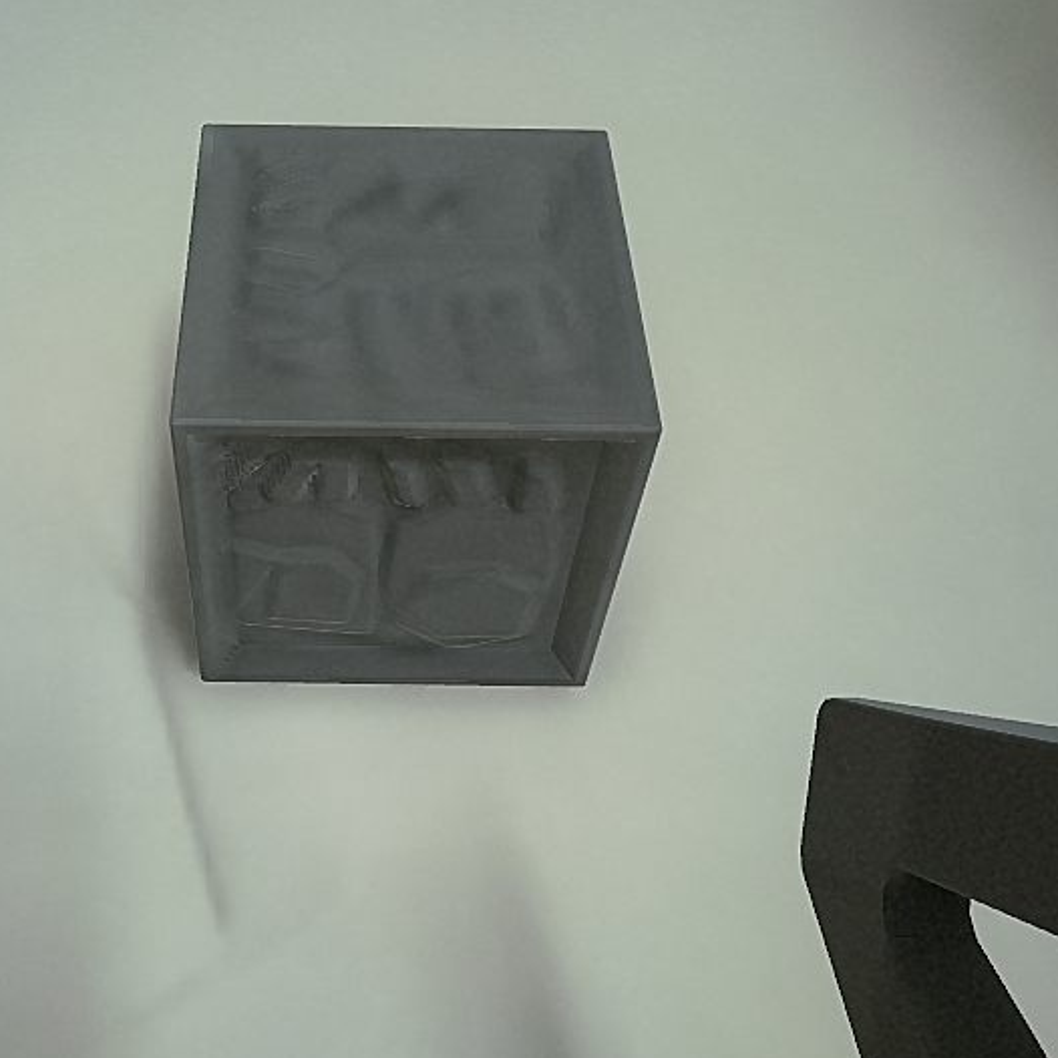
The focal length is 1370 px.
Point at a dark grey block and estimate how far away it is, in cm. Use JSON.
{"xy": [489, 373], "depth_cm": 15.4}
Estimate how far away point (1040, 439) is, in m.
0.219
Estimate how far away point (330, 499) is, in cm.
16.0
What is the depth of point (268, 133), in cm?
17.9
